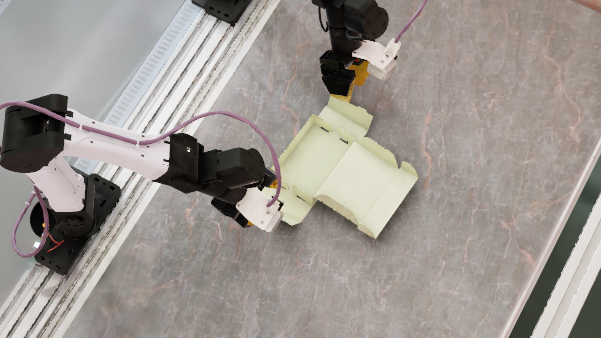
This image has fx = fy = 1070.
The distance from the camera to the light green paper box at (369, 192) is 2.00 m.
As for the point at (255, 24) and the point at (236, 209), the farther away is the point at (255, 24).
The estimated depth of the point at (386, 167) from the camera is 2.02 m.
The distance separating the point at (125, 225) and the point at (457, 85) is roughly 0.70 m.
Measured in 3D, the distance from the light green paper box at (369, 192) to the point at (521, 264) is 0.31 m.
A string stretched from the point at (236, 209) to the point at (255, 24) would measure 0.51 m.
